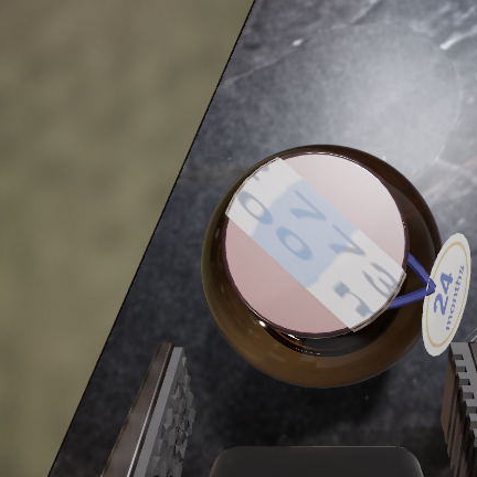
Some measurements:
How far should I advance the hand so its fingertips are level with the surface at <445, 6> (millimetres)? Digits only.
Answer:
301
how far r the fingers from the surface at <191, 356>
Report lengths in millimetres. Digits only.
Answer:
243
In this wrist-cam shot, is the surface at <187, 338> right of the fingers? True or false?
Answer:
false
How far left or right of the fingertips is the surface at <445, 6> (millimetres)?
Answer:
76 to the right
How far in the gripper's pointing direction does the surface at <187, 338> lie beyond the fingertips (millimetres)? Digits only.
Answer:
185
